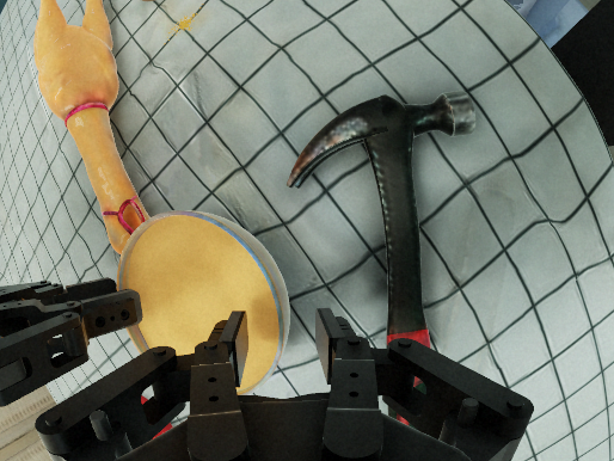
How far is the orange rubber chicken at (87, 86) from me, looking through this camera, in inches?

7.3 in.

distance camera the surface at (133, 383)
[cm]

7.4 cm.

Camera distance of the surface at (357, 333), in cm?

19.2 cm.

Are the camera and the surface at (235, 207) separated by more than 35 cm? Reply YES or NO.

NO.

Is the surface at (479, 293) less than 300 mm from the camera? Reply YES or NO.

YES.

